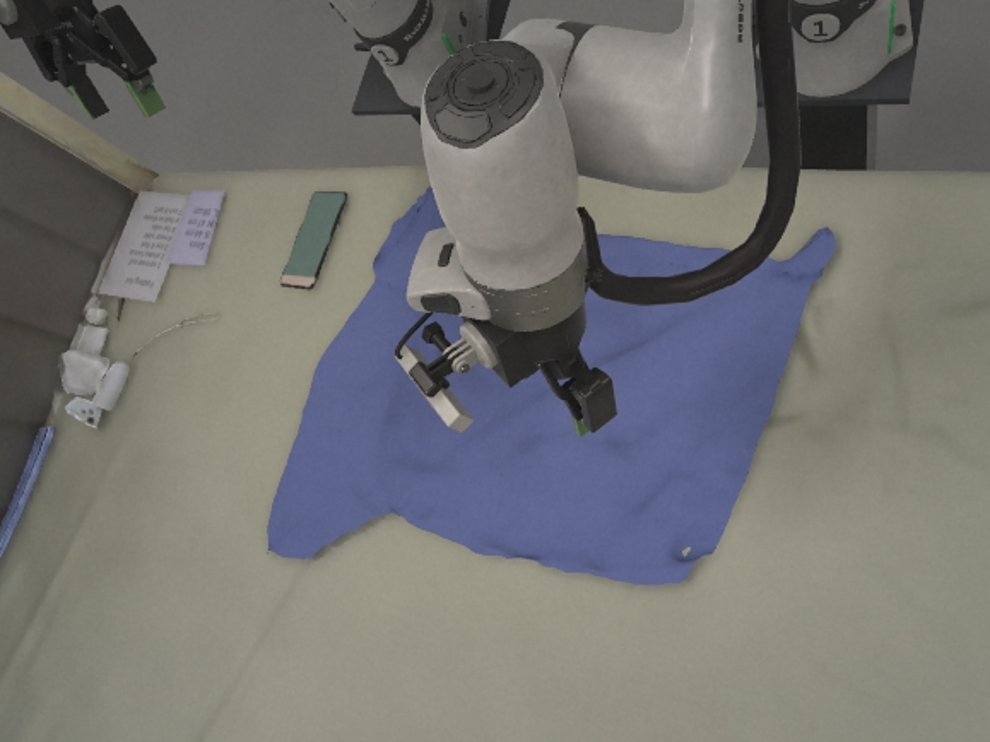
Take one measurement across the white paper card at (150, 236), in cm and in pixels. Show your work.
Actual span ≈ 20.9 cm
Edge pixels: (126, 297), (168, 193)
Span in pixels = √((168 − 126)² + (297 − 193)²) = 112 px
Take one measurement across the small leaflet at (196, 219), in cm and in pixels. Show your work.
Actual span ≈ 14.6 cm
Edge pixels: (185, 264), (205, 189)
Span in pixels = √((205 − 185)² + (264 − 189)²) = 78 px
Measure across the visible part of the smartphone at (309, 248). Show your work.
Actual span ≈ 17.3 cm
Edge pixels: (295, 288), (331, 191)
Span in pixels = √((331 − 295)² + (288 − 191)²) = 103 px
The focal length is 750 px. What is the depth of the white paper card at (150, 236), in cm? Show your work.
Depth = focal length × actual span ÷ span in pixels = 750 × 20.9 ÷ 112 = 140.0 cm
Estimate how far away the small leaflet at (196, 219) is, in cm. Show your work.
Depth = focal length × actual span ÷ span in pixels = 750 × 14.6 ÷ 78 = 140.4 cm
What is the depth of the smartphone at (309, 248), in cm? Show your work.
Depth = focal length × actual span ÷ span in pixels = 750 × 17.3 ÷ 103 = 126.0 cm
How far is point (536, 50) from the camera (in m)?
0.428
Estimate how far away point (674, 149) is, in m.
0.445
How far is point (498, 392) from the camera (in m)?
1.000
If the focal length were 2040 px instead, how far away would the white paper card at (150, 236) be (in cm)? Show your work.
Depth = focal length × actual span ÷ span in pixels = 2040 × 20.9 ÷ 112 = 380.7 cm
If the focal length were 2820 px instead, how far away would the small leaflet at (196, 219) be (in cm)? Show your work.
Depth = focal length × actual span ÷ span in pixels = 2820 × 14.6 ÷ 78 = 527.8 cm
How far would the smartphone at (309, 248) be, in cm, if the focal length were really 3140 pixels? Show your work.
Depth = focal length × actual span ÷ span in pixels = 3140 × 17.3 ÷ 103 = 527.4 cm
